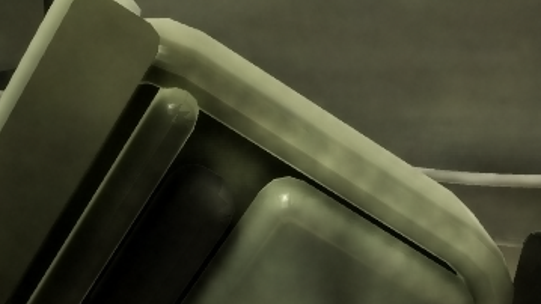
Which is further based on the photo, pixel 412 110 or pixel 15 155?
pixel 412 110

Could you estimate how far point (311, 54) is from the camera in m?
0.147

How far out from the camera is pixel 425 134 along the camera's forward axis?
6.49 inches

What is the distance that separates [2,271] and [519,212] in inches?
5.09

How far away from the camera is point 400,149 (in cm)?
16.7

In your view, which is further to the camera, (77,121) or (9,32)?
(9,32)

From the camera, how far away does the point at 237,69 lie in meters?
0.070

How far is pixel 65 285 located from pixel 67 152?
1.5 cm

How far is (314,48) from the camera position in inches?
5.75

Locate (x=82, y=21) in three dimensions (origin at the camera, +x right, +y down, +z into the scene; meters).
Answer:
(-0.014, -0.009, 0.055)

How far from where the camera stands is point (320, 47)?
0.146m

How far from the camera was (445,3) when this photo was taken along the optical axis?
13.9 centimetres

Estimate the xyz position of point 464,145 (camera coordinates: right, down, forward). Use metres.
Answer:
(0.042, -0.001, 0.167)

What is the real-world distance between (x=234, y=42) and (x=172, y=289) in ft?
0.265

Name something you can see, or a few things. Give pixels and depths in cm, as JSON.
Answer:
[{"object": "small rectangular holder", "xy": [168, 221], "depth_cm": 6.8}]

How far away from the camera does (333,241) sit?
0.070 meters

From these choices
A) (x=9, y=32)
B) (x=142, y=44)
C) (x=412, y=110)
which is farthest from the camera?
(x=412, y=110)

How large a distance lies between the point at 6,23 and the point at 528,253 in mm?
91
